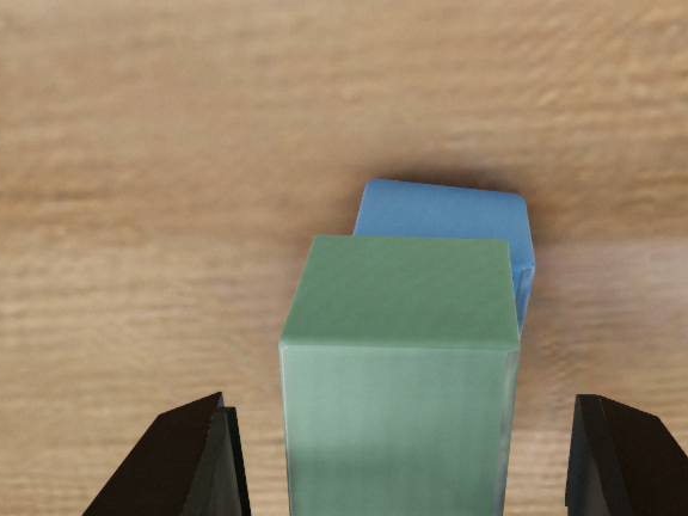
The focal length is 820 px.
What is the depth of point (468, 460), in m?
0.109
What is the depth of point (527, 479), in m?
0.189
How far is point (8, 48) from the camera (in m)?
0.143
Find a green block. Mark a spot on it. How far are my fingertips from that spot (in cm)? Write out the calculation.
Where the fingertips would meet: pixel (407, 461), depth ≈ 12.8 cm
Green block: pixel (386, 348), depth ≈ 10.1 cm
Forward = object depth - fingertip depth = 10.1 - 12.8 = -2.7 cm
Right of the fingertips ≈ -0.2 cm
Down from the fingertips ≈ -2.1 cm
Total distance = √(forward² + right² + down²) = √((-2.7)² + (-0.2)² + (-2.1)²) = 3.4 cm
